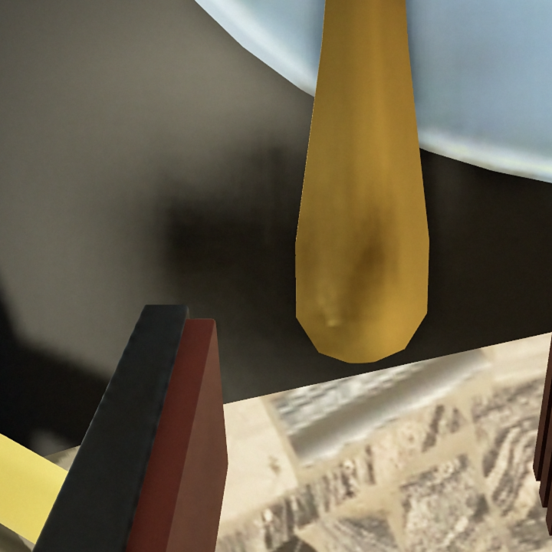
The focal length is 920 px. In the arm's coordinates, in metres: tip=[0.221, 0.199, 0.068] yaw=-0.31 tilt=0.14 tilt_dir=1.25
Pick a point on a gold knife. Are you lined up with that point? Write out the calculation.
Gold knife: pixel (31, 492)
Spot straight below the gripper: (372, 266)
Offset right in the image ~ -0.057 m
Offset up in the image ~ -0.042 m
Image right, in the arm's axes = (cos(yaw), sin(yaw)) = (cos(-0.31), sin(-0.31)) = (0.952, -0.305)
Image up, in the arm's axes = (-sin(yaw), cos(yaw)) = (0.305, 0.952)
Move = offset right * image right + offset up * image up = -0.057 * (0.952, -0.305) + (-0.042) * (0.305, 0.952) = (-0.067, -0.023) m
Goal = tip + move = (0.221, 0.199) + (-0.067, -0.023) = (0.154, 0.176) m
Length of the move = sqrt((-0.067)**2 + (-0.023)**2) = 0.071 m
Lined up (within 0.02 m)? 0.071 >= 0.02, so no
